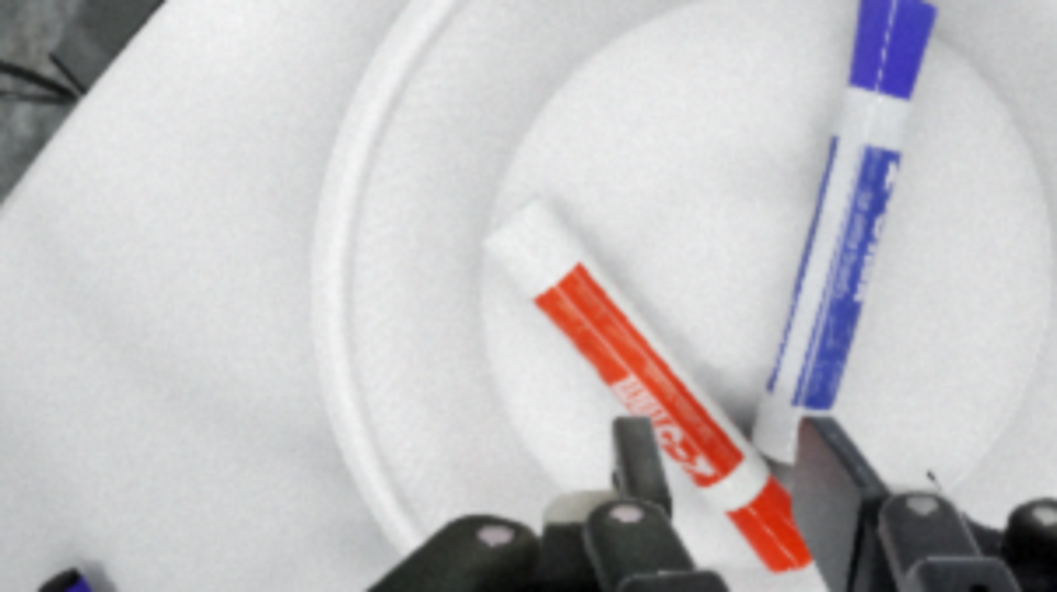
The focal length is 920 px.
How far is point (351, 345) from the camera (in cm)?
20.0
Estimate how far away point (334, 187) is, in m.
0.192
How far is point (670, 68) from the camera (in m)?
0.214
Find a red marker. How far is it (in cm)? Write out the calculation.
Pixel: (621, 331)
Edges: (507, 216), (751, 500)
Apparent size = sqrt((751 - 507)^2 + (500 - 216)^2) = 374 px
Real size ≈ 9.2 cm
Depth = focal length * real size / apparent size = 920 * 9.2 / 374 = 22.6 cm
